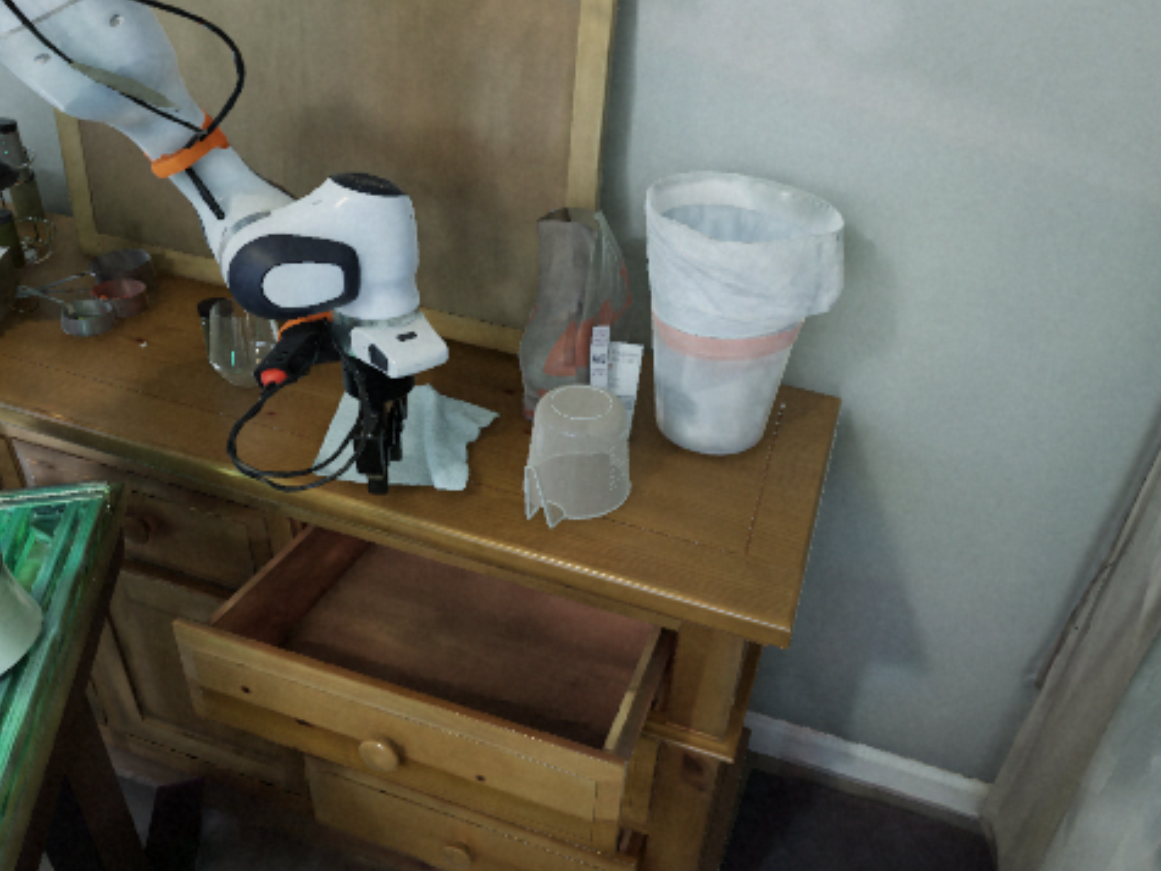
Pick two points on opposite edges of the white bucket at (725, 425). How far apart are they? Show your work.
Physical size ≈ 16.1 cm
Opposite edges: (653, 384), (772, 403)
Size in pixels = sqrt((772 - 653)^2 + (403 - 384)^2) = 121 px
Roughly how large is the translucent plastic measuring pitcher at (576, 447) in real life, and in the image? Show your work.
Physical size ≈ 15.7 cm
Opposite edges: (576, 386), (576, 519)
Size in pixels = 519 - 386 = 133 px
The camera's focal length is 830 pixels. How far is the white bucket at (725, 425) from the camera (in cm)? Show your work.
Distance from the camera = focal length * physical size / size in pixels = 830 * 16.1 / 121 = 110.4 cm
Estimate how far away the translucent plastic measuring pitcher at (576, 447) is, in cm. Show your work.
Distance from the camera = focal length * physical size / size in pixels = 830 * 15.7 / 133 = 98.0 cm
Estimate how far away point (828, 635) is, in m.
1.544
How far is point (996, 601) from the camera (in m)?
1.411
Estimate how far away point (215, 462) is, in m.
0.993
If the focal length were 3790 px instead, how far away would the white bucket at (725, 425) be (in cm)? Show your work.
Distance from the camera = focal length * physical size / size in pixels = 3790 * 16.1 / 121 = 504.3 cm
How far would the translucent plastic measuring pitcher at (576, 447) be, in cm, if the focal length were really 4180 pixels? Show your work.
Distance from the camera = focal length * physical size / size in pixels = 4180 * 15.7 / 133 = 493.4 cm
